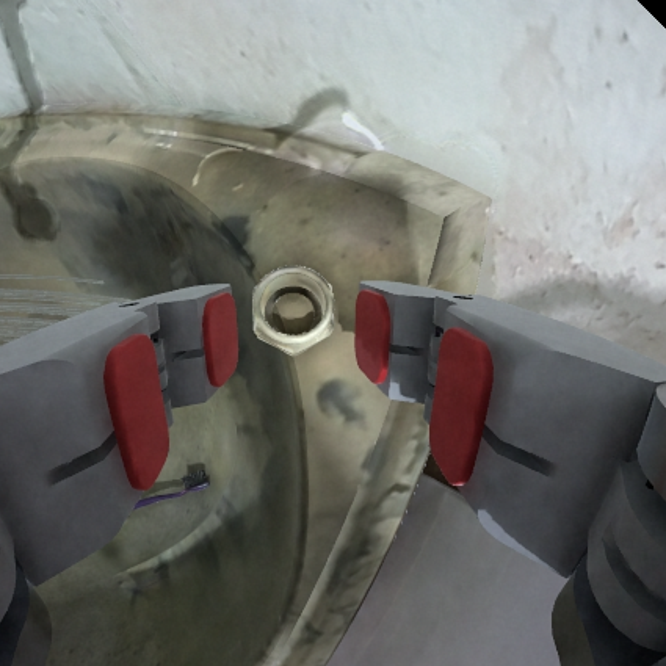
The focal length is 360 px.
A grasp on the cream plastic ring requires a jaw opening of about 4 cm.
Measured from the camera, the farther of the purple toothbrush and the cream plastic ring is the purple toothbrush.
